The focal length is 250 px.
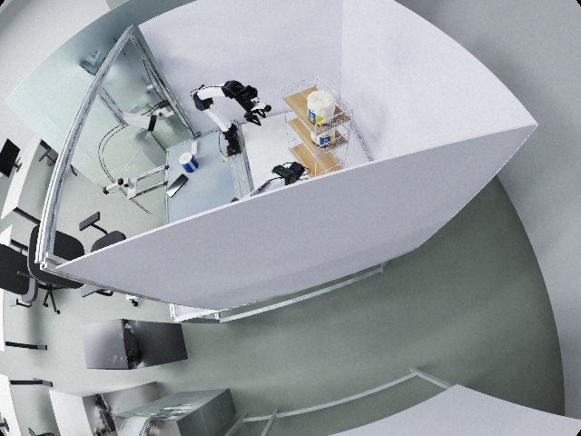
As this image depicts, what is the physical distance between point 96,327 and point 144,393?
0.78 meters

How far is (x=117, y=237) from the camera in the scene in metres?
1.72

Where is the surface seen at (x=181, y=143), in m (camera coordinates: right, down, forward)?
(-0.803, -0.543, 1.643)

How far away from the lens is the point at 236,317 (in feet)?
5.63

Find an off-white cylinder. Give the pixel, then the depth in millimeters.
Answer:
[320,106], 912 millimeters

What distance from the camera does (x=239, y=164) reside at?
4.841 feet

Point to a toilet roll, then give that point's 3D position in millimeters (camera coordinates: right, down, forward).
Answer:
(189,159), at (-632, -366, 1430)

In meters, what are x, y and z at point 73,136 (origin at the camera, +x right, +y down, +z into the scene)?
(-0.555, -0.207, 0.435)

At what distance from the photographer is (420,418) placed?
0.74m

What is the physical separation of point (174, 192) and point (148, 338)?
39.77 inches

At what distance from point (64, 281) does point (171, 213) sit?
110.3 centimetres

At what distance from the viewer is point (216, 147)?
5.179ft

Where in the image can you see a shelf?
[320, 163]

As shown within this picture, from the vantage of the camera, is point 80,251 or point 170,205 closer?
point 170,205

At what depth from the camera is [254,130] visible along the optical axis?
1.60 metres

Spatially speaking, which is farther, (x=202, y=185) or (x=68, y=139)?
(x=202, y=185)

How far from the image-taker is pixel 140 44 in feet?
2.89

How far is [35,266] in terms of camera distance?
105.7 cm

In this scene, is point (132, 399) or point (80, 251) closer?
point (132, 399)

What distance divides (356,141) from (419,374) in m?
1.66
